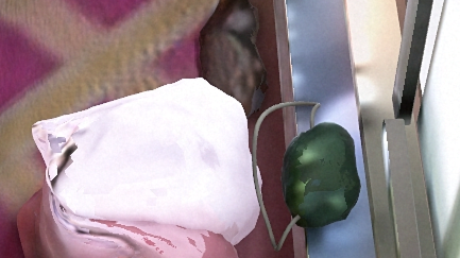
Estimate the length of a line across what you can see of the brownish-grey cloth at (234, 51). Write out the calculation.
Actual size ≈ 8.9 cm
Edge pixels: (199, 57), (257, 48)
Size in the image = √((257 - 199)² + (57 - 48)²) = 59 px
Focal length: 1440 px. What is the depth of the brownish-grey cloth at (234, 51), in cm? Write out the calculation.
Distance from the camera = focal length · actual size / size in the image = 1440 · 8.9 / 59 = 217.2 cm
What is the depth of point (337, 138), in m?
1.768
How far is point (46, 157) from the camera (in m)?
1.888
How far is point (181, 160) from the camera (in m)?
1.904
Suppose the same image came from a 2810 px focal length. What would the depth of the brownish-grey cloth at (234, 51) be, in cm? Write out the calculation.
Distance from the camera = focal length · actual size / size in the image = 2810 · 8.9 / 59 = 423.9 cm
